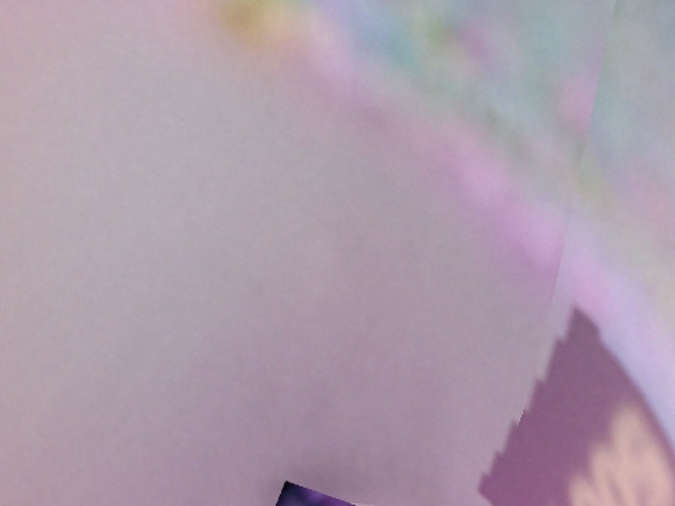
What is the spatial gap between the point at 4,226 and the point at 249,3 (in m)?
0.04

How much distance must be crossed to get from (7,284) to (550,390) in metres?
0.07

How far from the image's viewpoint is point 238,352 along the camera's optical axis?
0.11m

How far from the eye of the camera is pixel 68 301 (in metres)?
0.09

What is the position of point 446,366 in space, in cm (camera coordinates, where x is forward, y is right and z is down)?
(11.7, 1.9, 1.9)

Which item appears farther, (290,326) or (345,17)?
(290,326)

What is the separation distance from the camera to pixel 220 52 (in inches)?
3.30

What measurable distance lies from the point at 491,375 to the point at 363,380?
1.04 inches

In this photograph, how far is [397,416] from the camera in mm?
133

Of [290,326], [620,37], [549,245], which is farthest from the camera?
[290,326]

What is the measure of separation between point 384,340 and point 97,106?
0.06 m

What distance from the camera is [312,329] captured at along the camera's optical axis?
0.384 ft

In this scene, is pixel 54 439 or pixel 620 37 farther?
pixel 54 439

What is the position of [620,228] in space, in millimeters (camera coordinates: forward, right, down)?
(73, 30, -3)

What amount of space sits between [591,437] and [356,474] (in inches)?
2.71

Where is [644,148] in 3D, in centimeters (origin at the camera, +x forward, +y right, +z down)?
(6.6, 3.0, -1.0)

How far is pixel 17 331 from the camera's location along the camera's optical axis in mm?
85

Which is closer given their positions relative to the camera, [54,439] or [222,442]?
[54,439]

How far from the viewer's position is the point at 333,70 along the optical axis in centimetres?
8.6

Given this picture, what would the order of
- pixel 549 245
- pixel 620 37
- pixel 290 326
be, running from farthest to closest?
pixel 290 326 > pixel 549 245 > pixel 620 37

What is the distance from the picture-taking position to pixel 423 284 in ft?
0.35

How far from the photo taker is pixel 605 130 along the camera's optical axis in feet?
0.23

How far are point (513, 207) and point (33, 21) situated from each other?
59mm
